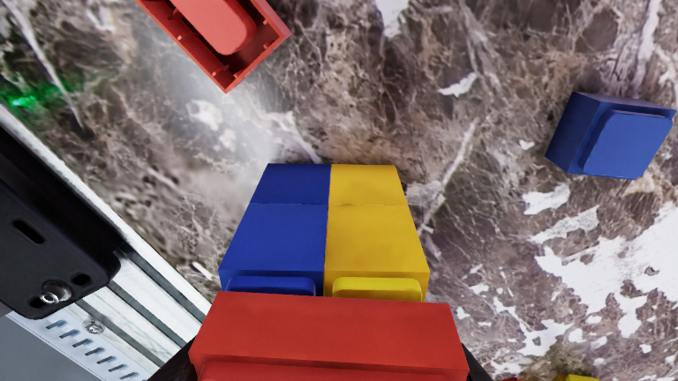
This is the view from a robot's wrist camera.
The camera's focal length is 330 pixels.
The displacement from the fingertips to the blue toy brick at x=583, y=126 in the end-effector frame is 0.102m right, 0.043m up and 0.080m forward.
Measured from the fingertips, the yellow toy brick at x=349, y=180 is 0.077m away.
